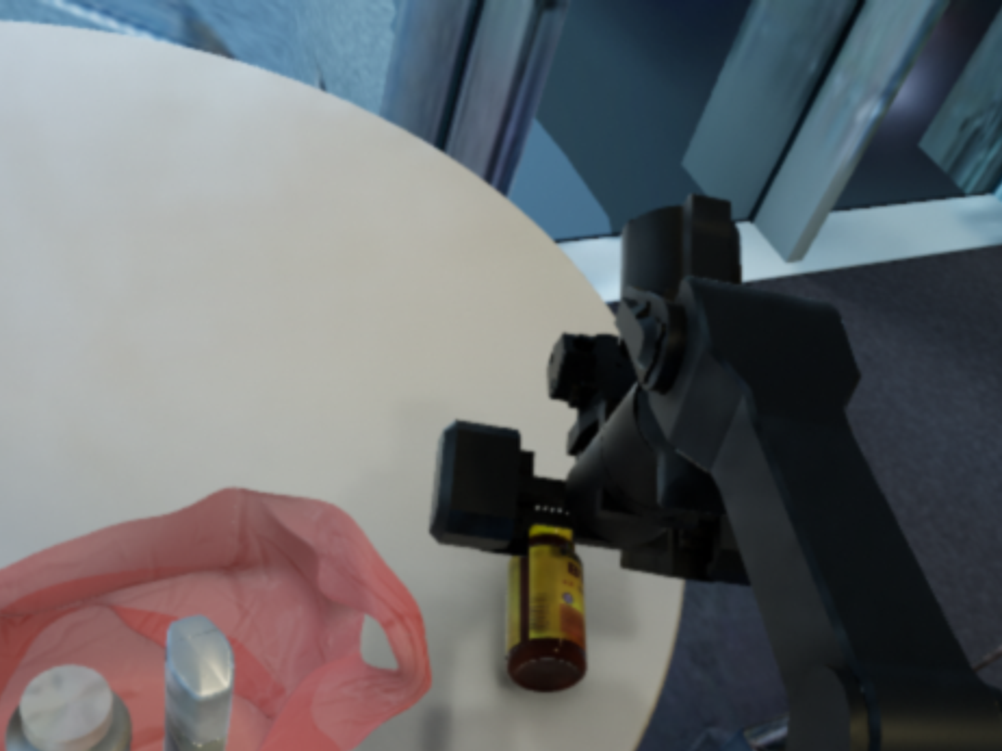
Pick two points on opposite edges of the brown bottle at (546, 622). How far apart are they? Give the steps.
Actual size ≈ 10.2 cm
Edge pixels: (546, 533), (546, 692)
Apparent size = 692 - 533 = 159 px
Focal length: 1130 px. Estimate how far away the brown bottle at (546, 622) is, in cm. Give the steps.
Depth = focal length · actual size / apparent size = 1130 · 10.2 / 159 = 72.5 cm
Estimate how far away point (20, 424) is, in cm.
73.5
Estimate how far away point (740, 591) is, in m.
2.217
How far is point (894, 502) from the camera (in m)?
2.508
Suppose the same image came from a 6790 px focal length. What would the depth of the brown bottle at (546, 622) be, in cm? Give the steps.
Depth = focal length · actual size / apparent size = 6790 · 10.2 / 159 = 435.6 cm
